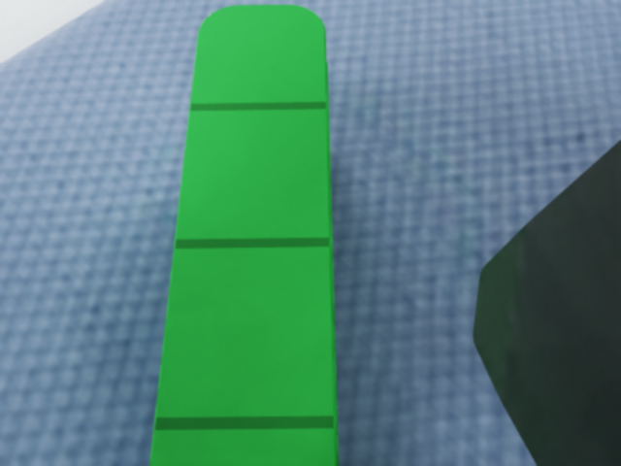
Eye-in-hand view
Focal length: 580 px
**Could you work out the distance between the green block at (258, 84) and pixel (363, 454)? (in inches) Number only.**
3.7

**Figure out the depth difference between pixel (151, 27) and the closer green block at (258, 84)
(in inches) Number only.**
3.4

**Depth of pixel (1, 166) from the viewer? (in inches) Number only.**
7.3

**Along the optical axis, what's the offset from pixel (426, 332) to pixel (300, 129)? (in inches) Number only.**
-1.6

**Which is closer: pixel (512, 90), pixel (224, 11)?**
pixel (224, 11)

